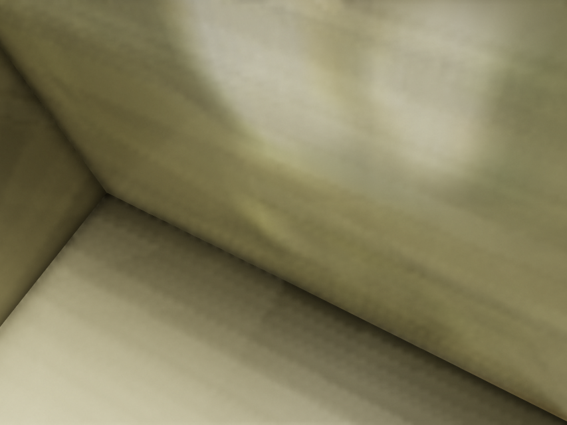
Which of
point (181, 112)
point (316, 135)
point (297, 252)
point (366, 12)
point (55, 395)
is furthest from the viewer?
point (55, 395)

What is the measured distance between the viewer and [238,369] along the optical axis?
0.942ft

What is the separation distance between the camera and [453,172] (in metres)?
0.154

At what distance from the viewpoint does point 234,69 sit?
168mm

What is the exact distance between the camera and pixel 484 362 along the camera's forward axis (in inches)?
10.07

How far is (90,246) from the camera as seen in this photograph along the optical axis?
0.331 metres

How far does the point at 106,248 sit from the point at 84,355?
0.060 m

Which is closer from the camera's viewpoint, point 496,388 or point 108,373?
point 496,388

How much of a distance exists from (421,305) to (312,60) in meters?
0.129

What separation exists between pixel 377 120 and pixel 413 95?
17 mm

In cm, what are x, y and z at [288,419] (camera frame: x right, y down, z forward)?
(0.2, 9.5, 27.3)

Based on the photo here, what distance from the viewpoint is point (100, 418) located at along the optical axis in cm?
28.4

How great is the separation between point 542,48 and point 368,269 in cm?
14.1

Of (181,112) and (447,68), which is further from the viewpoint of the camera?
(181,112)

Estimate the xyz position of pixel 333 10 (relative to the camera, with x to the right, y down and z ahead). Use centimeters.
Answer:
(1.1, -4.4, 12.9)

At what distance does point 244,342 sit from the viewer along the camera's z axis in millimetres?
293

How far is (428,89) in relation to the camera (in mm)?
133

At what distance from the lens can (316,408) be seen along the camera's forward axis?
0.274 meters

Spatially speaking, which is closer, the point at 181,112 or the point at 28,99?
the point at 181,112

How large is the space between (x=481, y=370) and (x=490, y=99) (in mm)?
176

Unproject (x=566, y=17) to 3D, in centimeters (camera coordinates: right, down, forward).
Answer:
(4.8, -3.3, 10.0)

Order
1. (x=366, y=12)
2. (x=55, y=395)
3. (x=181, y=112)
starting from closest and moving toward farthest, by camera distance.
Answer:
(x=366, y=12) → (x=181, y=112) → (x=55, y=395)

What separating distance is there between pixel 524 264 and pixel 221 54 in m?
0.106
